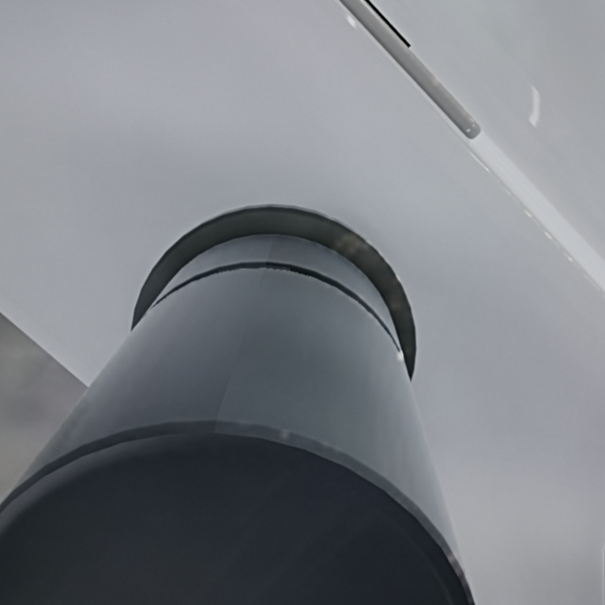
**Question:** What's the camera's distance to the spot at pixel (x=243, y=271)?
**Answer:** 0.099 m

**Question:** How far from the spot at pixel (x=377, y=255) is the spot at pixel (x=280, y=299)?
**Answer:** 0.043 m

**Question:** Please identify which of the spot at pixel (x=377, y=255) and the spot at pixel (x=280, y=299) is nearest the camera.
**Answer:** the spot at pixel (x=280, y=299)

